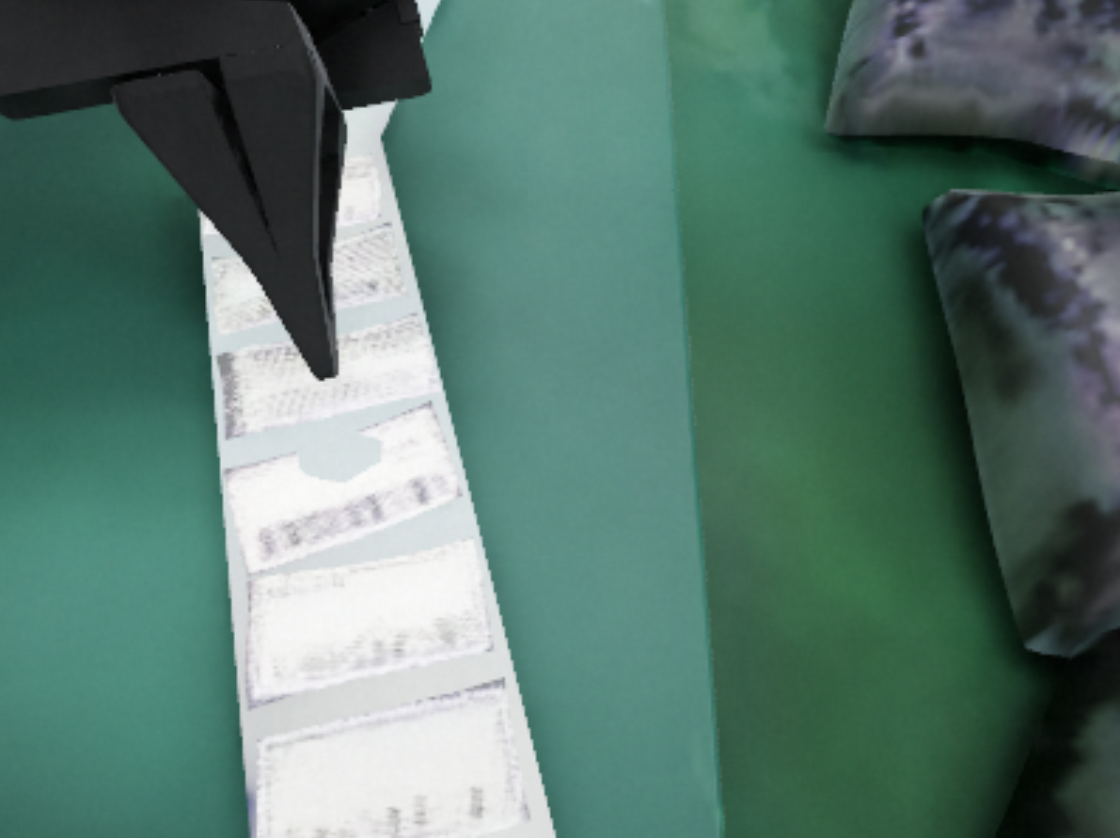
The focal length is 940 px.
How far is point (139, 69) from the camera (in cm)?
20.9
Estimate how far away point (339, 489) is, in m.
0.25
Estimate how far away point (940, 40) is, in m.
0.33
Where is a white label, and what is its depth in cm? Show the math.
Pixel: (447, 751)
Edges: (257, 816), (515, 750)
Apparent span = sqrt((515 - 257)^2 + (816 - 750)^2) = 266 px
Actual span: about 5.6 cm
Depth = focal length * actual span / apparent span = 940 * 5.6 / 266 = 19.8 cm
